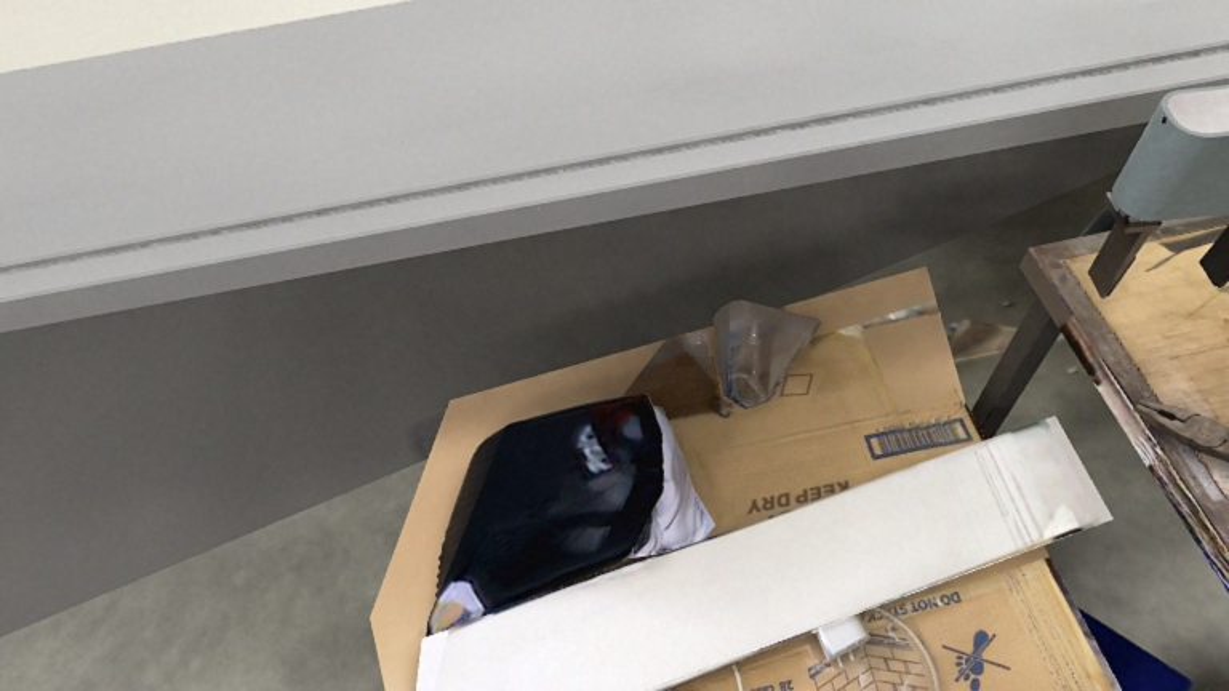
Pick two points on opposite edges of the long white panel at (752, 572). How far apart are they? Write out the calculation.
Physical size: about 12.8 cm
Edge pixels: (737, 528), (779, 646)
Size in pixels = sqrt((779 - 737)^2 + (646 - 528)^2) = 125 px
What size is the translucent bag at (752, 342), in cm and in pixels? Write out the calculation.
Physical size: about 12.8 cm
Edge pixels: (721, 390), (775, 309)
Size in pixels = sqrt((775 - 721)^2 + (390 - 309)^2) = 97 px
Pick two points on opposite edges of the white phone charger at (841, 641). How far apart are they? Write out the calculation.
Physical size: about 5.0 cm
Edge pixels: (822, 650), (867, 631)
Size in pixels = sqrt((867 - 822)^2 + (650 - 631)^2) = 49 px
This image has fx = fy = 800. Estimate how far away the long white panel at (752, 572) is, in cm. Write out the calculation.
Distance = focal length * physical size / size in pixels = 800 * 12.8 / 125 = 81.9 cm
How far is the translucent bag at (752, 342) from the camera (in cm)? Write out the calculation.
Distance = focal length * physical size / size in pixels = 800 * 12.8 / 97 = 105.6 cm
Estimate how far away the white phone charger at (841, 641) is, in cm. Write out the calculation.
Distance = focal length * physical size / size in pixels = 800 * 5.0 / 49 = 81.6 cm
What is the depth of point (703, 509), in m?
0.93
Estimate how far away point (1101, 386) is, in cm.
74.0
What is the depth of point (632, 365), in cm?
105.8
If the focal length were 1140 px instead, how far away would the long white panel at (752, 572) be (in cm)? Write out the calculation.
Distance = focal length * physical size / size in pixels = 1140 * 12.8 / 125 = 116.7 cm
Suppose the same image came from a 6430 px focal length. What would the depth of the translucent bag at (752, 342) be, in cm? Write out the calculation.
Distance = focal length * physical size / size in pixels = 6430 * 12.8 / 97 = 848.5 cm
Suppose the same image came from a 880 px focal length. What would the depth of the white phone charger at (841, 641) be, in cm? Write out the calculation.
Distance = focal length * physical size / size in pixels = 880 * 5.0 / 49 = 89.8 cm
